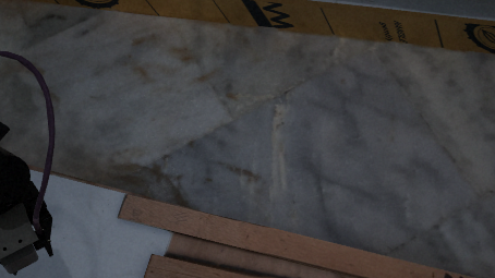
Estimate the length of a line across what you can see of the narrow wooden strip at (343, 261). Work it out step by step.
Physical size ≈ 4.9 cm
Opposite edges: (340, 274), (347, 246)
Size in pixels = √((347 - 340)² + (274 - 246)²) = 29 px
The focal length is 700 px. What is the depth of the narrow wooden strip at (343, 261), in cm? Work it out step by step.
Distance = focal length × physical size / size in pixels = 700 × 4.9 / 29 = 118.3 cm
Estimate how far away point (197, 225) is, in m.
1.175
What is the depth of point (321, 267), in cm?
114.1
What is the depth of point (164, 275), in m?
1.130
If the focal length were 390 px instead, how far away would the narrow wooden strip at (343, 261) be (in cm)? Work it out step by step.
Distance = focal length × physical size / size in pixels = 390 × 4.9 / 29 = 65.9 cm
